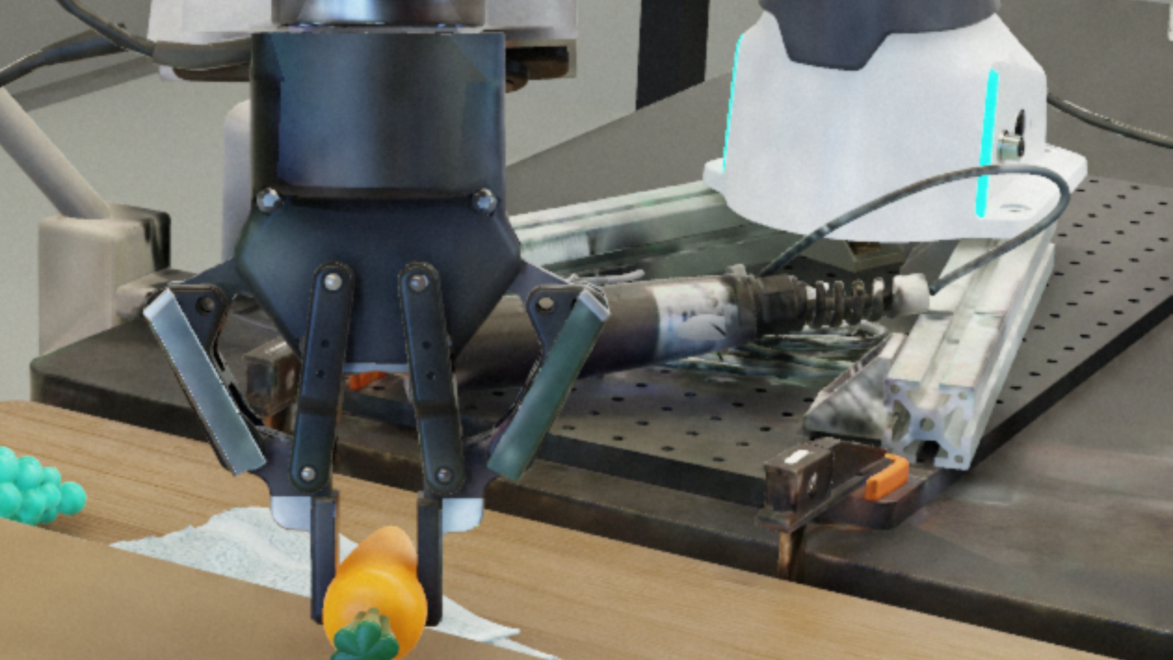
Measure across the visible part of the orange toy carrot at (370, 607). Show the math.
Real size ≈ 3.0 cm
Edges: (323, 615), (425, 600)
Size in the image = √((425 - 323)² + (615 - 600)²) = 103 px
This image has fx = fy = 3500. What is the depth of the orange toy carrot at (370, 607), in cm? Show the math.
Distance = focal length × real size / size in the image = 3500 × 3.0 / 103 = 101.9 cm
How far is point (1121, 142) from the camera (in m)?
2.216
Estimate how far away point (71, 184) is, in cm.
180.2
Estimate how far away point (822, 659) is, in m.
1.400
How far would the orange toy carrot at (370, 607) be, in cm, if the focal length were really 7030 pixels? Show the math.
Distance = focal length × real size / size in the image = 7030 × 3.0 / 103 = 204.8 cm
